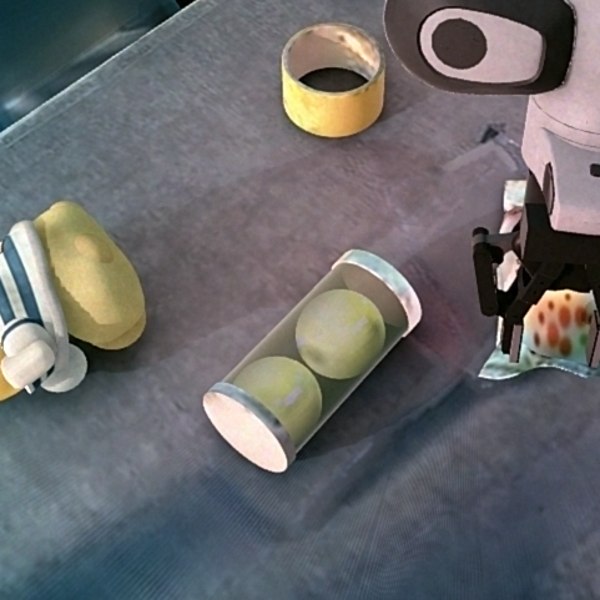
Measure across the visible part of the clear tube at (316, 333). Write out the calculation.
Real size ~ 7.0 cm
Edge pixels: (291, 310), (364, 377)
Apparent size = sqrt((364 - 291)**2 + (377 - 310)**2) = 99 px
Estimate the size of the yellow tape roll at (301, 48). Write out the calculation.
Real size ~ 9.9 cm
Edge pixels: (333, 22), (333, 137)
Apparent size = 137 - 22 = 115 px
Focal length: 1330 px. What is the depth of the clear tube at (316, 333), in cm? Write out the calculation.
Depth = focal length * real size / apparent size = 1330 * 7.0 / 99 = 94.0 cm
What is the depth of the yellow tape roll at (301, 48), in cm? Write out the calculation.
Depth = focal length * real size / apparent size = 1330 * 9.9 / 115 = 114.5 cm
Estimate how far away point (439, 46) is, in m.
0.755
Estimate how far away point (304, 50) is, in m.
1.141
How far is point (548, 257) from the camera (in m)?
0.798
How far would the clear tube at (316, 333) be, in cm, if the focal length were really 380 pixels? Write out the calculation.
Depth = focal length * real size / apparent size = 380 * 7.0 / 99 = 26.9 cm
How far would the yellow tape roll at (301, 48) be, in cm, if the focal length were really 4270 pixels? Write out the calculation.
Depth = focal length * real size / apparent size = 4270 * 9.9 / 115 = 367.6 cm
